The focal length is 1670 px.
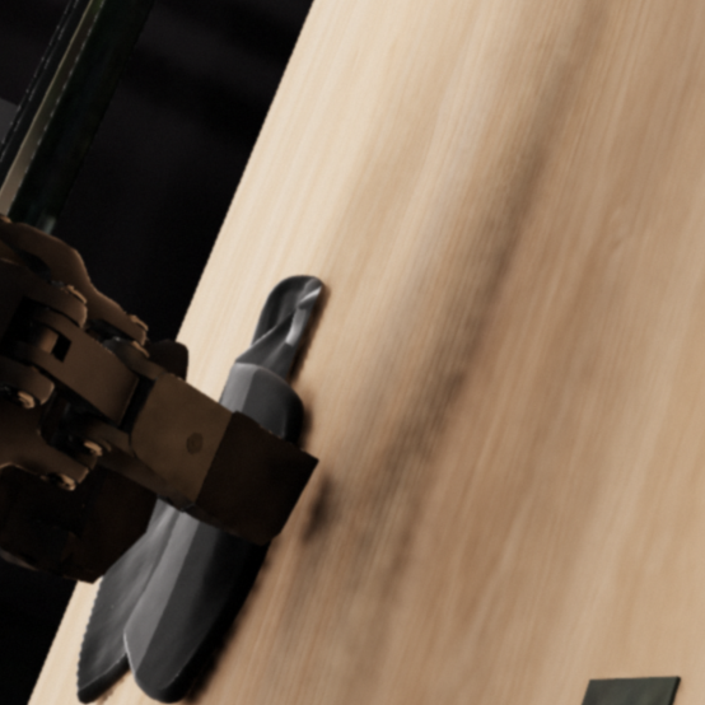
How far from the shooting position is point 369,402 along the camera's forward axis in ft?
1.154

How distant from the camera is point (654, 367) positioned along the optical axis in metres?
0.219

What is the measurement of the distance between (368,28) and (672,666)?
1.383 feet

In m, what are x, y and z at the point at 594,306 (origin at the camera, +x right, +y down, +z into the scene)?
(0.036, -0.007, 0.249)

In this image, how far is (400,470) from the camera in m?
0.309

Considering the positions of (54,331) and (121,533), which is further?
(121,533)

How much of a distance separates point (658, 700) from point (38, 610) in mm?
2173

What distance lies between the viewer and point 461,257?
0.332m

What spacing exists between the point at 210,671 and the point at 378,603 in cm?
11.0

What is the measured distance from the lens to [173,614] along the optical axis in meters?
0.407

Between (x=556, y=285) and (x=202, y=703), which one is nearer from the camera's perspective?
(x=556, y=285)

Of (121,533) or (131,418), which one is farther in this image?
(121,533)

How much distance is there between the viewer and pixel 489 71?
37.6 cm

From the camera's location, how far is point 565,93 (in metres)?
0.311

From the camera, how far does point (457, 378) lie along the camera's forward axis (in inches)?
11.78

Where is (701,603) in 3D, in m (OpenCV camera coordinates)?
(0.037, 0.027, 0.181)

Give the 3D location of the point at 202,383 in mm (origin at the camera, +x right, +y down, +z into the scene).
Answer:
(-53, 11, 588)

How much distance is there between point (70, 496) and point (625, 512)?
0.677ft

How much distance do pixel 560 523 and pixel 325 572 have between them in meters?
0.109

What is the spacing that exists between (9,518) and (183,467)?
6.6 cm

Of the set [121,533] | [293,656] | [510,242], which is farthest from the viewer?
[121,533]

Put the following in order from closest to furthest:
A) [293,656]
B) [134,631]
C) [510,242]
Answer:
1. [510,242]
2. [293,656]
3. [134,631]

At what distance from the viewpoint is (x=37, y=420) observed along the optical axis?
1.062ft
